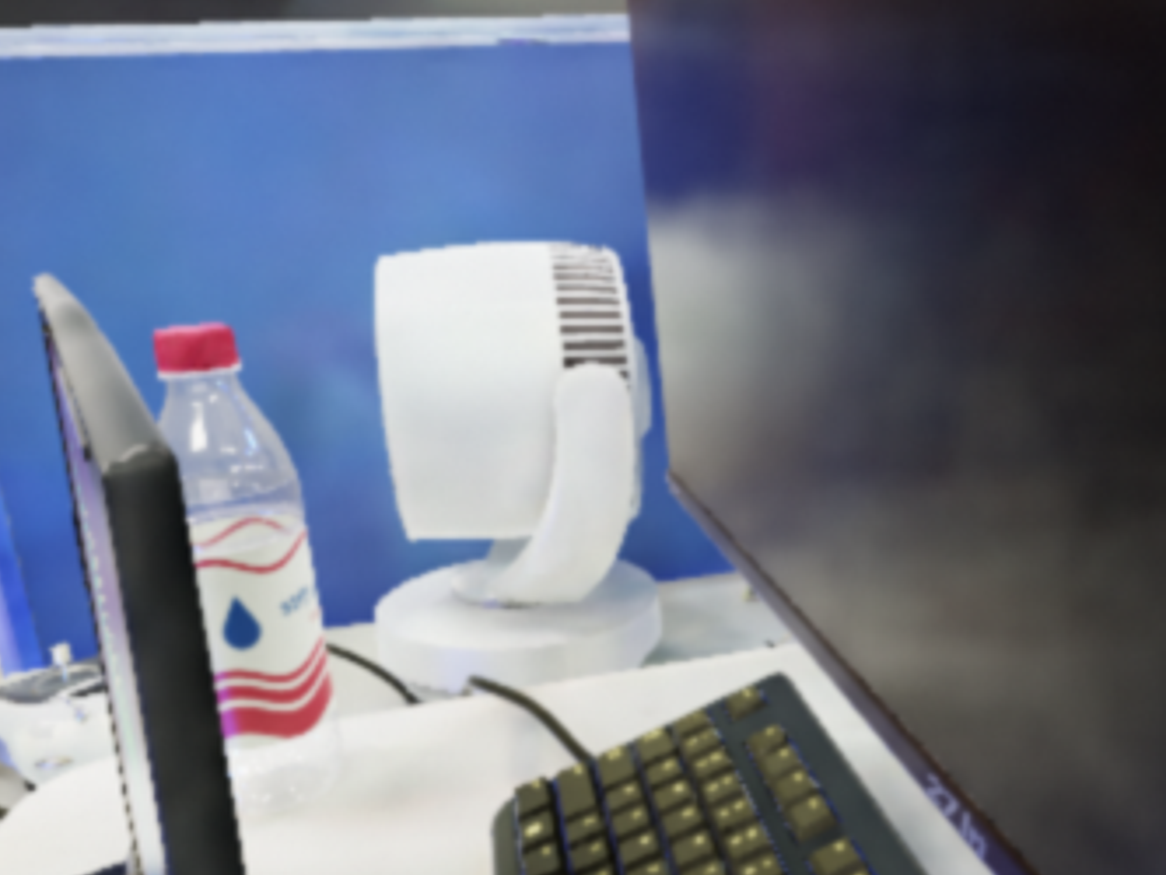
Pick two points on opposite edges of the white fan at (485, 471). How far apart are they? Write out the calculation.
Real size ≈ 15.0 cm
Edge pixels: (392, 476), (640, 464)
Size in pixels = √((640 - 392)² + (476 - 464)²) = 248 px
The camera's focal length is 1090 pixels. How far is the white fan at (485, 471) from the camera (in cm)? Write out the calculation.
Distance from the camera = focal length · real size / size in pixels = 1090 · 15.0 / 248 = 65.9 cm
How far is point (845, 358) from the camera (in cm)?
26.8
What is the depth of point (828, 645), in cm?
31.3
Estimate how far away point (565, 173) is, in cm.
83.7
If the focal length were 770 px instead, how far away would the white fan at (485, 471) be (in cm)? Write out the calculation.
Distance from the camera = focal length · real size / size in pixels = 770 · 15.0 / 248 = 46.6 cm
